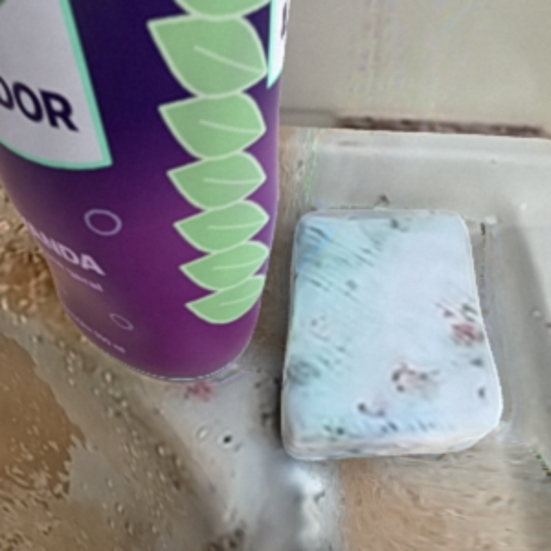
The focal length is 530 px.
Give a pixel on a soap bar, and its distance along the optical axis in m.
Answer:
(355, 300), 0.157 m

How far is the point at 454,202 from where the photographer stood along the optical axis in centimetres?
18.8

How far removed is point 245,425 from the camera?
15.9 cm

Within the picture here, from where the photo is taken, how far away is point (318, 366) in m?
0.145

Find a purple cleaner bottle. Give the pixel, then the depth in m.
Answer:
(81, 90), 0.076 m

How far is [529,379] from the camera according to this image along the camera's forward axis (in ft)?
0.526

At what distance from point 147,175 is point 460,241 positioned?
0.113 metres

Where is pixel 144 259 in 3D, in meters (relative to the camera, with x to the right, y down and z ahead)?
(-0.027, -0.003, 0.107)

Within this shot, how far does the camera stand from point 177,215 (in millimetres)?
102

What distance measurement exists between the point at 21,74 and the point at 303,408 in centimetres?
10.0

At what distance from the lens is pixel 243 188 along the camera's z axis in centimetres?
11.1

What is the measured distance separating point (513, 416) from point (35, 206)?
14.1cm

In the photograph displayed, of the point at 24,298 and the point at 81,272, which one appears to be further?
the point at 24,298

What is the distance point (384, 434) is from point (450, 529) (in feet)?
0.107

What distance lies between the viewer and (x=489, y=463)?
0.503 ft

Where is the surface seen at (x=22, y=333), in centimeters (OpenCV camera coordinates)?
(-8.8, 2.0, 18.1)

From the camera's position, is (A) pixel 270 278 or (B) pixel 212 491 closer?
(B) pixel 212 491

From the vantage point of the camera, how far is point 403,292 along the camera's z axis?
0.159m

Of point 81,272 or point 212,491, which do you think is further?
point 212,491
